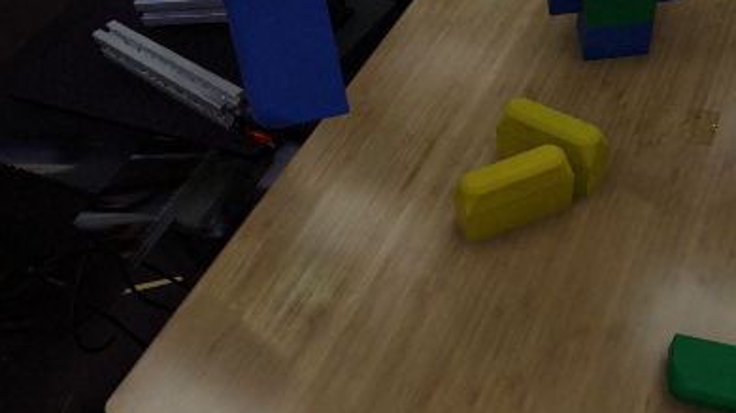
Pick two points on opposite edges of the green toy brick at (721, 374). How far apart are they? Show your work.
Physical span ~ 4.4 cm
Edge pixels: (714, 410), (728, 345)
Span in pixels = sqrt((728 - 714)**2 + (410 - 345)**2) = 66 px
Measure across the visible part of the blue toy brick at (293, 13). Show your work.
Physical span ~ 6.3 cm
Edge pixels: (230, 27), (328, 6)
Span in pixels = sqrt((328 - 230)**2 + (27 - 6)**2) = 100 px
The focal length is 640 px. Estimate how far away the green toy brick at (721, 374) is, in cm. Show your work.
Distance = focal length * physical span / span in pixels = 640 * 4.4 / 66 = 42.7 cm
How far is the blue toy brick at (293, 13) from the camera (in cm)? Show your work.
Distance = focal length * physical span / span in pixels = 640 * 6.3 / 100 = 40.3 cm
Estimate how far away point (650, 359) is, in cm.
46.6
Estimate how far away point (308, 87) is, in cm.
41.2
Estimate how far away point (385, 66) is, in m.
0.732
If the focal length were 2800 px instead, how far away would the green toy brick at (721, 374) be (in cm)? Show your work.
Distance = focal length * physical span / span in pixels = 2800 * 4.4 / 66 = 186.7 cm
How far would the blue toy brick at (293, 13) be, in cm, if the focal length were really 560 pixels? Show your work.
Distance = focal length * physical span / span in pixels = 560 * 6.3 / 100 = 35.3 cm
